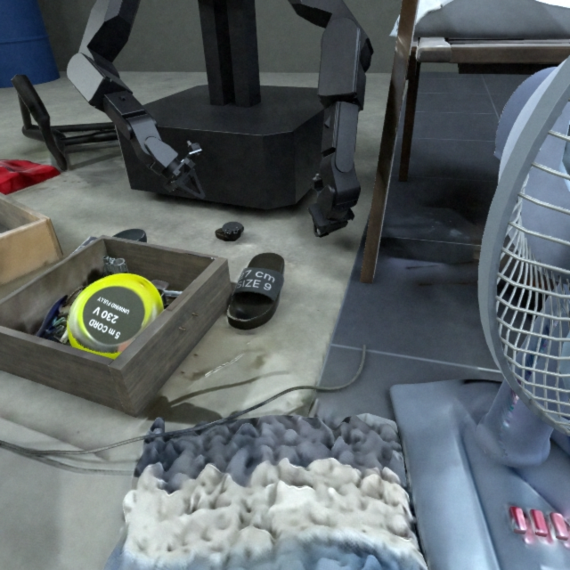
(1) The surface at <495, 341> from the grey cable at <80, 451>, distance? In cm, please.
Solution: 60.7
(2) Estimate depth: the red cloth at <19, 178>. In cm, please.
Solution: 156.7
(3) The black slipper at <250, 313> — depth? In cm, please.
Solution: 91.4
(4) What's the camera's distance to the wooden tool box at <36, 354>? In cm, please.
Solution: 74.2
